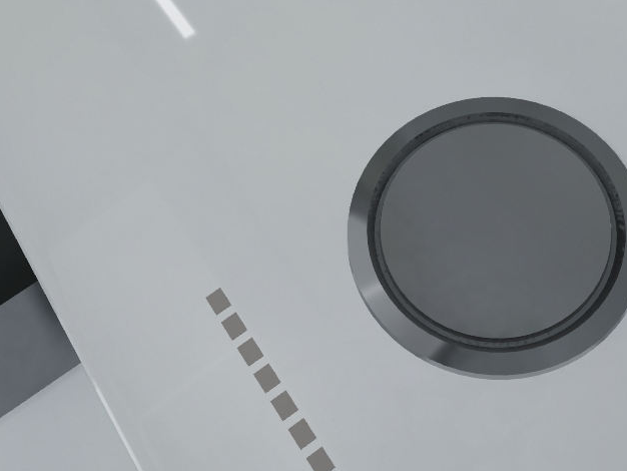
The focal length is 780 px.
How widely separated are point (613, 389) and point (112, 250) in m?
0.115

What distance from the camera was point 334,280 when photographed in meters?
0.174

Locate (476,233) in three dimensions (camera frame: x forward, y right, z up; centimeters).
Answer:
(16.8, 3.6, 0.0)

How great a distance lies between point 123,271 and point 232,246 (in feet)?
0.085

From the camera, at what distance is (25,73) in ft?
0.686

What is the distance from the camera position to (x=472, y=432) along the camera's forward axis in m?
0.158

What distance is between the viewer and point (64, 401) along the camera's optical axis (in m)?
0.525

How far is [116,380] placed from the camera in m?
0.176

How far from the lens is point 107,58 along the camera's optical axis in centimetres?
20.6

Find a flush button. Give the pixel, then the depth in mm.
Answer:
[498,215], 169 mm

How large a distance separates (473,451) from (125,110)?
11.7 cm

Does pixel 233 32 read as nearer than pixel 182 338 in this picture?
No

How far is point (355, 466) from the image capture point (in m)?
0.160

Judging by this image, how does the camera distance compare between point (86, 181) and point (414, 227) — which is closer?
point (414, 227)

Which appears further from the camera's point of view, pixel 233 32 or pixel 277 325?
pixel 233 32

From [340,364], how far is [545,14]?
99 mm

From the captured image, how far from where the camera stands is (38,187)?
196 millimetres

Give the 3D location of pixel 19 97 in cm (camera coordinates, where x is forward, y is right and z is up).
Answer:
(20.7, -7.6, 3.6)
